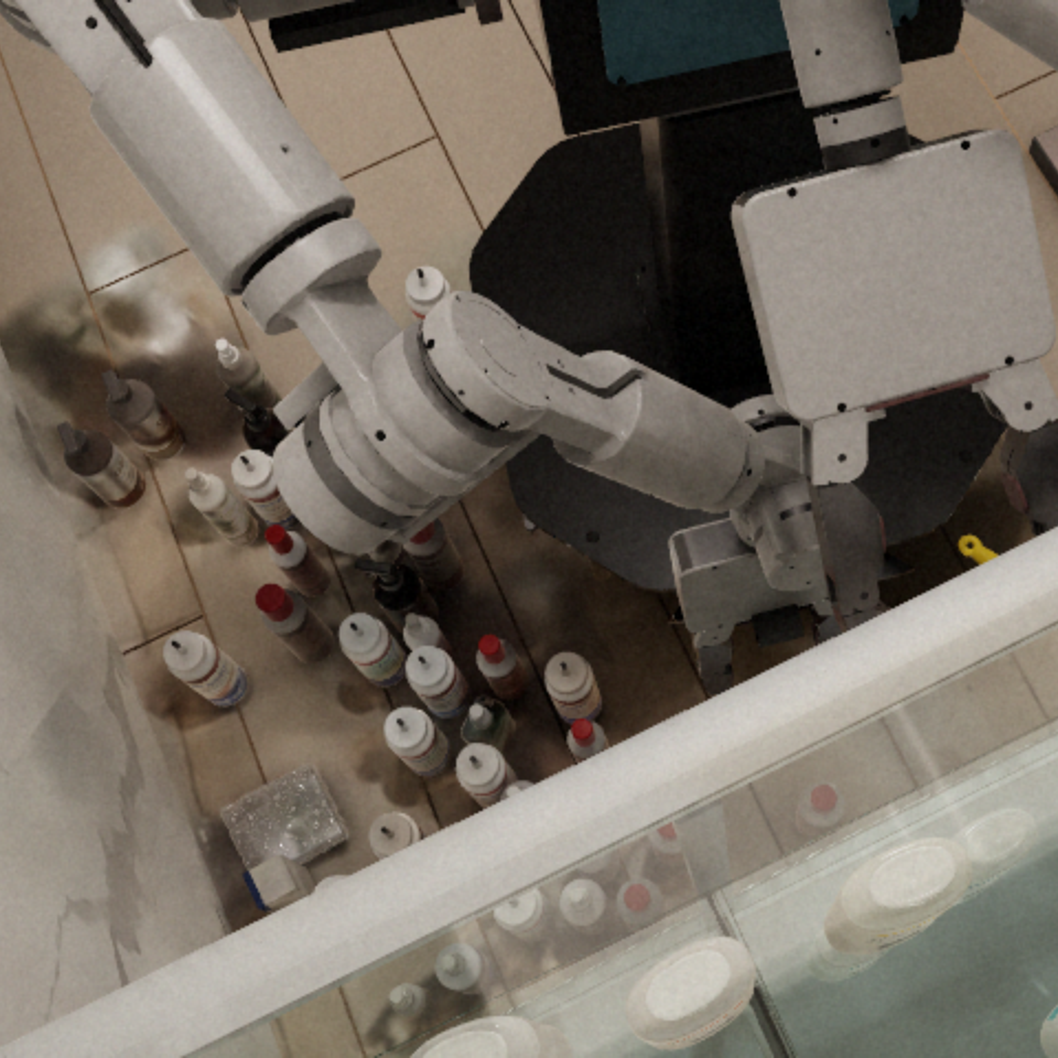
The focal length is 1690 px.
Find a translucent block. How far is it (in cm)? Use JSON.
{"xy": [305, 803], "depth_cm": 184.1}
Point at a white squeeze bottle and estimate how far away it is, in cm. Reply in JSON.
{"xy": [448, 706], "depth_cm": 184.4}
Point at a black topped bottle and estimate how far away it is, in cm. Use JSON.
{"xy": [87, 461], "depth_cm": 187.4}
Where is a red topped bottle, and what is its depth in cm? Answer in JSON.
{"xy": [300, 635], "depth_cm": 182.1}
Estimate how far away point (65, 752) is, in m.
1.544
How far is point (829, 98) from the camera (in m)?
0.884
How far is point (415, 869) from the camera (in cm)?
79.9
